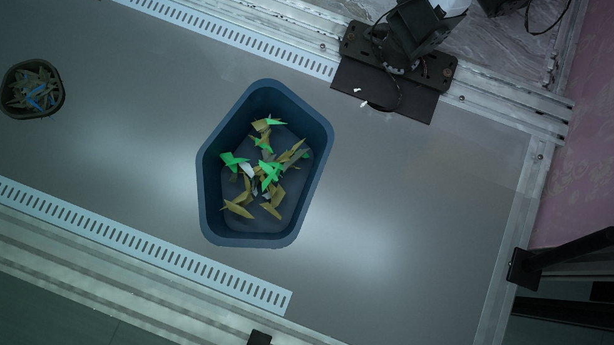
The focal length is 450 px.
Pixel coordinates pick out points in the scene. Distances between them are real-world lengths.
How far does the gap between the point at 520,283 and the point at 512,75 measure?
356mm

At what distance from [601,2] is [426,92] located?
0.391m

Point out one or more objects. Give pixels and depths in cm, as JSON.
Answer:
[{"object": "blue tub", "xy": [251, 145], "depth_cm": 73.5}, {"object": "dark tray", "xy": [34, 97], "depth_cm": 72.8}]

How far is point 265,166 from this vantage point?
67.6 cm

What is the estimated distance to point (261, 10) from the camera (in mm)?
806

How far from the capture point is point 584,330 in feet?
4.708

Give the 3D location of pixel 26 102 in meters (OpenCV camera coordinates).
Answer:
(-0.453, -0.114, 0.727)

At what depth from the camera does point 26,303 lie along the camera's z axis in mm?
1384

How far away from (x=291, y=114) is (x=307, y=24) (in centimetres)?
20.5

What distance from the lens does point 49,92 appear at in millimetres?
730

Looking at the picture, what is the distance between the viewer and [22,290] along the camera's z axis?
1.392 metres

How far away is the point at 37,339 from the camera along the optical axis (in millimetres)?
1362

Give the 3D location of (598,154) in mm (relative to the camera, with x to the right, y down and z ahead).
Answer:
(428, -27, 661)

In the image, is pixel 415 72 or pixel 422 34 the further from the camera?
pixel 415 72

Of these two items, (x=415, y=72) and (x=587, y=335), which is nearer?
(x=415, y=72)

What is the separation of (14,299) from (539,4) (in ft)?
5.258

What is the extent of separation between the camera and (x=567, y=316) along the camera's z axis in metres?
0.825

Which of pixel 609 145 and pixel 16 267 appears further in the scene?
pixel 16 267
